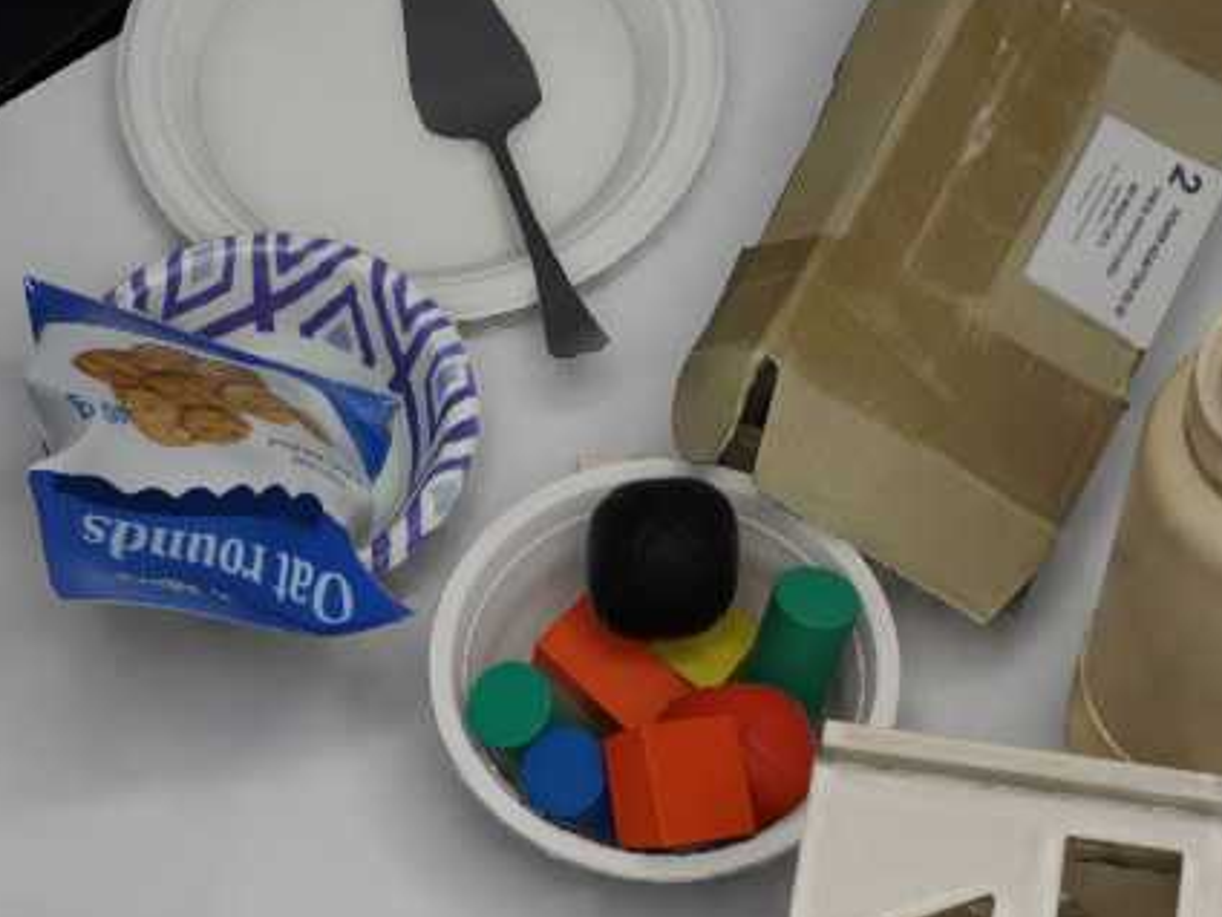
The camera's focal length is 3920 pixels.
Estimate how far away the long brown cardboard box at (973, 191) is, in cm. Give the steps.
Physical size ≈ 13.9 cm
Edge pixels: (818, 112), (1172, 294)
Size in the image = √((1172 − 818)² + (294 − 112)²) = 398 px
Distance from the camera = focal length × physical size / size in the image = 3920 × 13.9 / 398 = 136.9 cm
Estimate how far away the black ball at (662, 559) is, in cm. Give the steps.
Physical size ≈ 5.5 cm
Edge pixels: (662, 475), (662, 642)
Size in the image = 642 − 475 = 167 px
Distance from the camera = focal length × physical size / size in the image = 3920 × 5.5 / 167 = 129.1 cm
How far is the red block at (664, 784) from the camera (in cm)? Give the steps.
Physical size ≈ 4.3 cm
Edge pixels: (611, 793), (742, 772)
Size in the image = √((742 − 611)² + (793 − 772)²) = 133 px
Distance from the camera = focal length × physical size / size in the image = 3920 × 4.3 / 133 = 126.7 cm
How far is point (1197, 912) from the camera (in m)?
1.17
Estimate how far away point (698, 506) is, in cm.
128.6
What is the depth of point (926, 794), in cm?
119.0
